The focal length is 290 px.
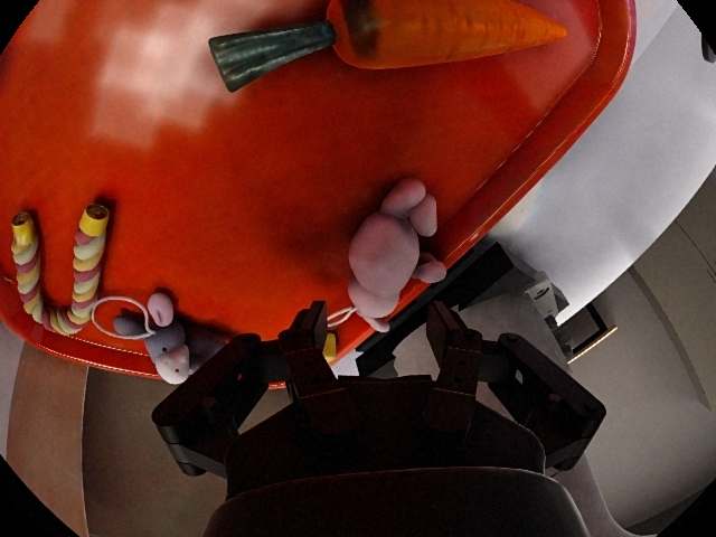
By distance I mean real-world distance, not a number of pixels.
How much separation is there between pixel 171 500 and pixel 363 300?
27.6cm

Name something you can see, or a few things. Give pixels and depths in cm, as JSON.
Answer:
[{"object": "carrot", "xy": [454, 35], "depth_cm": 5.9}, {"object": "gray plush toy", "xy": [162, 344], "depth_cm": 14.5}, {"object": "pink plush toy", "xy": [389, 257], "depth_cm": 13.2}]

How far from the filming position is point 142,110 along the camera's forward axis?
7.3 centimetres

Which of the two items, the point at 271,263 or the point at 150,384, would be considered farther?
the point at 150,384

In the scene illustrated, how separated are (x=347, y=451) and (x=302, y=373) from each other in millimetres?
29

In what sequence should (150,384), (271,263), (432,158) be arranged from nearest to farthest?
(432,158), (271,263), (150,384)

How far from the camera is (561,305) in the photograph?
27.1 centimetres

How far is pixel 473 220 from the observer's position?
15.2cm

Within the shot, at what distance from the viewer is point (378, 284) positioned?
0.460 feet

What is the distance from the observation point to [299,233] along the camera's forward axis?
0.142 meters

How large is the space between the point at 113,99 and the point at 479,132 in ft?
0.517

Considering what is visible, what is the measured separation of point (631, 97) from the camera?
0.117 metres

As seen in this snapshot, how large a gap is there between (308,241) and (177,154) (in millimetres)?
78

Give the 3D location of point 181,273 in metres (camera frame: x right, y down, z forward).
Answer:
(-0.098, 0.003, 0.140)

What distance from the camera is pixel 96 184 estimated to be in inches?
3.34

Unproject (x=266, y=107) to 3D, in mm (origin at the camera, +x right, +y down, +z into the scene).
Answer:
(-33, -59, 90)

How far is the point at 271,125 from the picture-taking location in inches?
3.79

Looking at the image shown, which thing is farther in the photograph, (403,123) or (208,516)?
(208,516)
